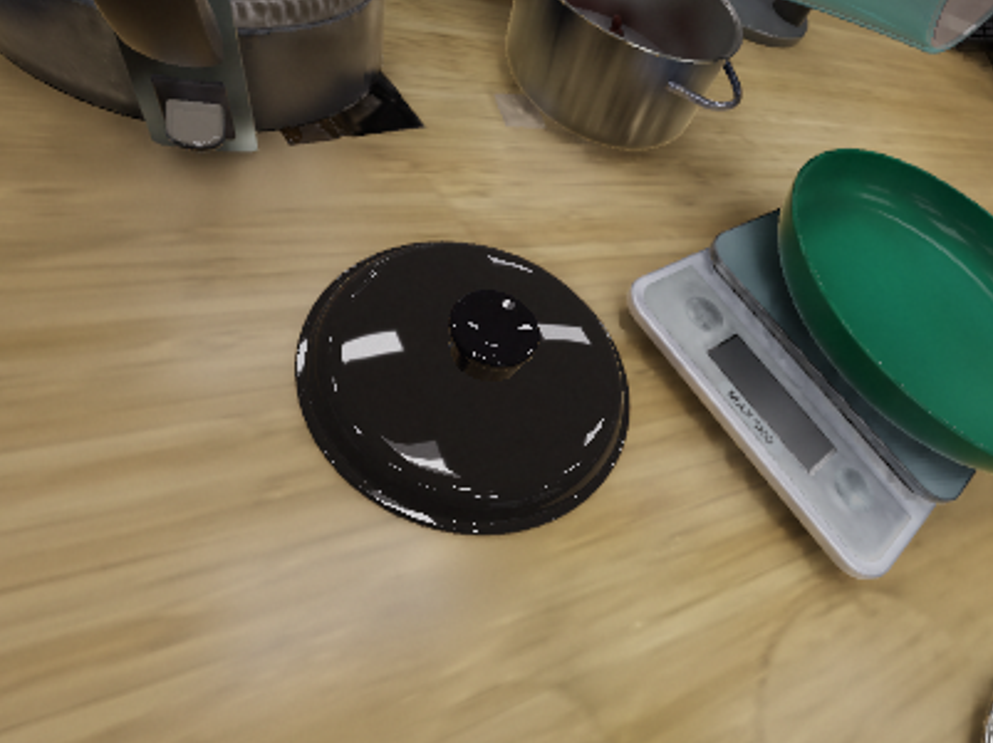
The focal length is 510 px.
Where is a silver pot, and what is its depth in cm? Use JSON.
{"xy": [674, 68], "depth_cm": 23.8}
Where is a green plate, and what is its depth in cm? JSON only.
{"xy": [971, 390], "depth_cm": 23.9}
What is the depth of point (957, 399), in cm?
23.1
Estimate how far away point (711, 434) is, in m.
0.21
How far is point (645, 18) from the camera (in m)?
0.31
